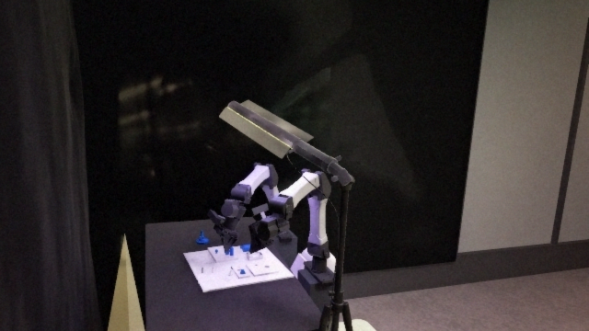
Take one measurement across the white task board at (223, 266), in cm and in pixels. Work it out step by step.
True size: about 37.9 cm
Endpoints: (192, 272), (276, 258)
Size in pixels = sqrt((276 - 192)^2 + (272 - 258)^2) = 85 px
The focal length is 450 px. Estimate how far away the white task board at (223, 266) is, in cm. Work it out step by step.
Depth = focal length * true size / size in pixels = 450 * 37.9 / 85 = 200.6 cm
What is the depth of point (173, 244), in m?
2.193
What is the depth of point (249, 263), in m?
1.993
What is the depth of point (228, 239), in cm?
192.6
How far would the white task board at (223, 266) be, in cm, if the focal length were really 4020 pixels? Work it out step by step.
Depth = focal length * true size / size in pixels = 4020 * 37.9 / 85 = 1792.4 cm
